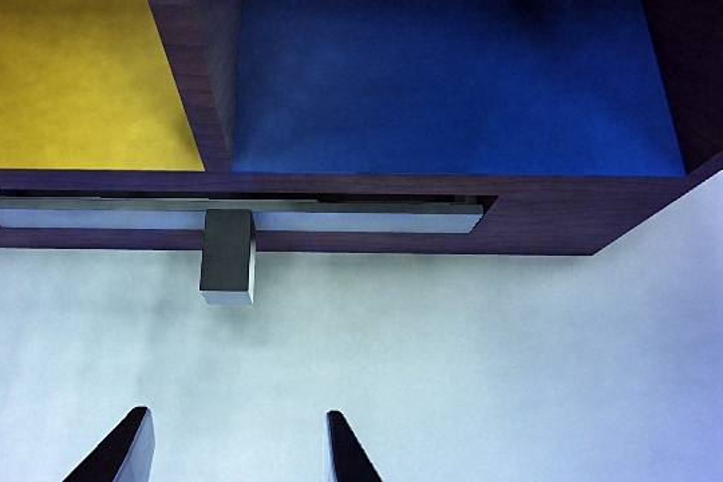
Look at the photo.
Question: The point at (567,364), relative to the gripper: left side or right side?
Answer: Going by the photo, right.

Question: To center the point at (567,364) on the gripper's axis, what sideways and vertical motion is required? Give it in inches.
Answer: To line the gripper up with the point at (567,364) in its own frame, it should move 3.5in to the right and 1.0in down.

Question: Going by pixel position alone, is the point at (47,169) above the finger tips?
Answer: Yes.

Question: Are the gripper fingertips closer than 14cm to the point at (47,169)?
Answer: Yes

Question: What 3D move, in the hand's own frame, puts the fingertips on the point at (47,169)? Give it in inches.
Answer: Shift 1.8in to the left, 1.5in up and 1.7in forward.

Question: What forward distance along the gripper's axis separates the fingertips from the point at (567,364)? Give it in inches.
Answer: About 2.0in along the axis.

